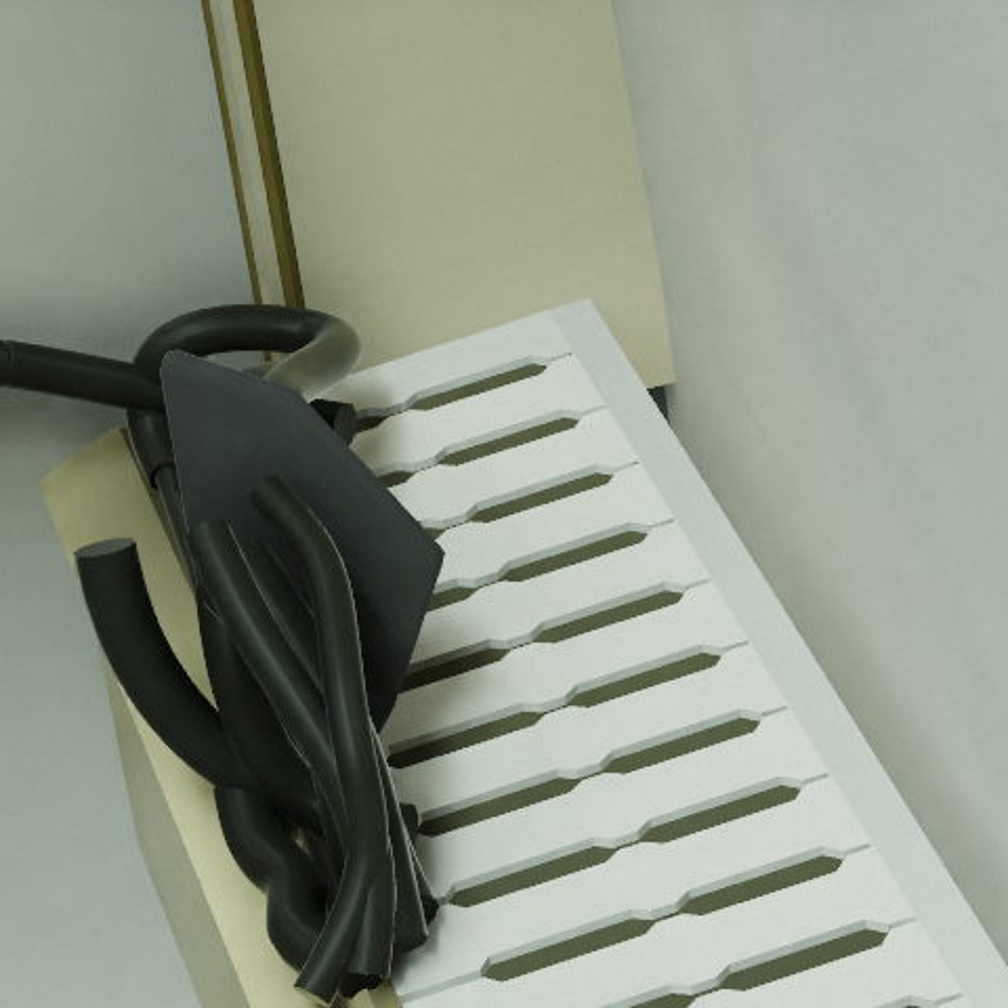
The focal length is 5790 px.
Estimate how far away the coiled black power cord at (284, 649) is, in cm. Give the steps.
True size ≈ 3.0 cm
Opposite edges: (136, 708), (432, 591)
Size in the image = √((432 − 136)² + (708 − 591)²) = 318 px
Depth = focal length × true size ÷ size in the image = 5790 × 3.0 ÷ 318 = 54.6 cm
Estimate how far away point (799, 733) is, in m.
0.536
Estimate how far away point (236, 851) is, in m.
0.532
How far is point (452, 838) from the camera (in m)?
0.534
